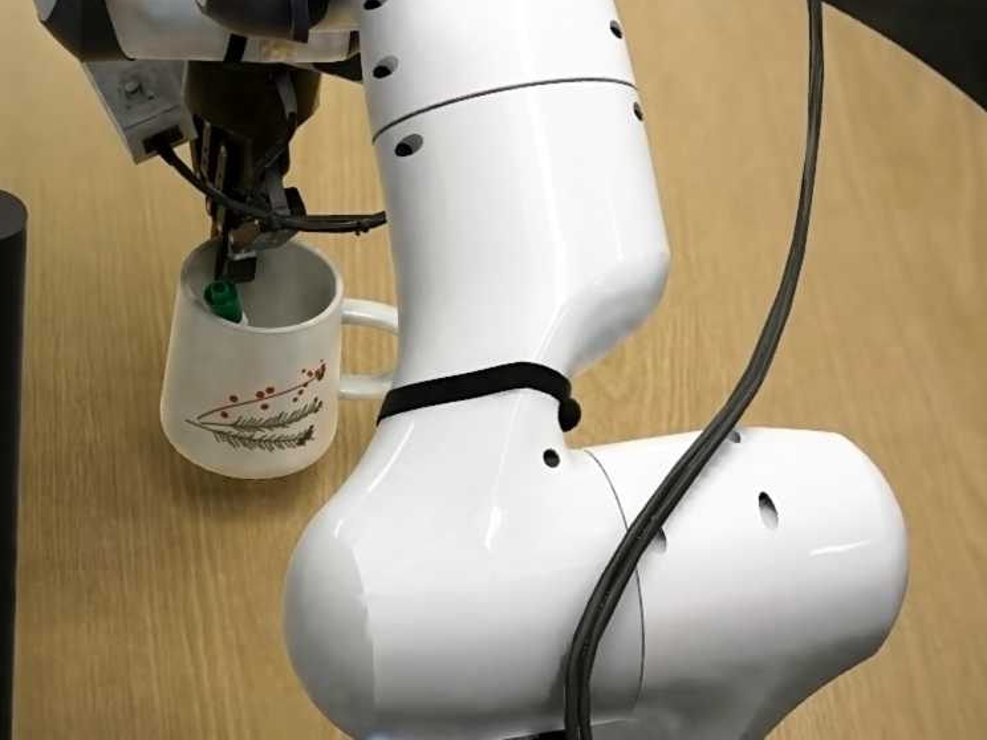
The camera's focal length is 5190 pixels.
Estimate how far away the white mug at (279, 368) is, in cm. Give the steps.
True size ≈ 13.3 cm
Edges: (263, 479), (299, 240)
Size in pixels = sqrt((299 - 263)^2 + (479 - 240)^2) = 242 px
Distance = focal length * true size / size in pixels = 5190 * 13.3 / 242 = 285.2 cm
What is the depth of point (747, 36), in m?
3.22
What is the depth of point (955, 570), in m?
2.87
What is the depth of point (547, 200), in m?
2.06
